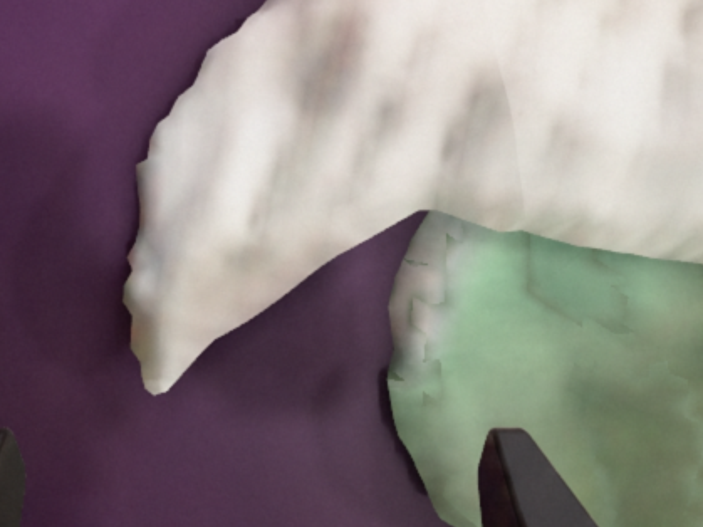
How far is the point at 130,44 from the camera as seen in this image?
0.316 metres

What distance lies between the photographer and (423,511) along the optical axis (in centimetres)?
32.9

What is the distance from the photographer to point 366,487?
0.328 m

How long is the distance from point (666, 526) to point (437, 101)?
0.540ft

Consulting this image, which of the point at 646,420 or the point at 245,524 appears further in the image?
the point at 245,524

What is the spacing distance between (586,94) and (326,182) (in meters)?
0.080

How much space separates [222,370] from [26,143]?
0.369ft

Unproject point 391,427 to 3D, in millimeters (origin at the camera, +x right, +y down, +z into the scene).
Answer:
(15, 62, 327)

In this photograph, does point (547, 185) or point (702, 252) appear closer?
point (547, 185)

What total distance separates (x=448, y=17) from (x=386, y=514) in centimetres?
18.2

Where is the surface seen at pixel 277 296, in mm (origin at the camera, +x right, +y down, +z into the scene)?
(-26, 12, 308)

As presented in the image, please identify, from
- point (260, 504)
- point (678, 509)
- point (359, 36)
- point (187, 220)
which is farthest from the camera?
point (260, 504)

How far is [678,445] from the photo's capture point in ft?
0.982

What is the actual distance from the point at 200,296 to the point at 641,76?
15.2 centimetres

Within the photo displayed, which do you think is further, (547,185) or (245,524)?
(245,524)

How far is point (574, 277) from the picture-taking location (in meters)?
0.305

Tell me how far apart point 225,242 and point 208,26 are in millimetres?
91

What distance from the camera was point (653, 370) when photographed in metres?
0.306

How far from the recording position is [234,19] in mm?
318

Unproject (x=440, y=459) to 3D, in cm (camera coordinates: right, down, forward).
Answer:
(3.0, 6.7, 29.9)

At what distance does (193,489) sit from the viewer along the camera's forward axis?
32.5cm

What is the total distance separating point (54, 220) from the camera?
1.043 ft

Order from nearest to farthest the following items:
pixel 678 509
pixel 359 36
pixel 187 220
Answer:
pixel 359 36, pixel 187 220, pixel 678 509
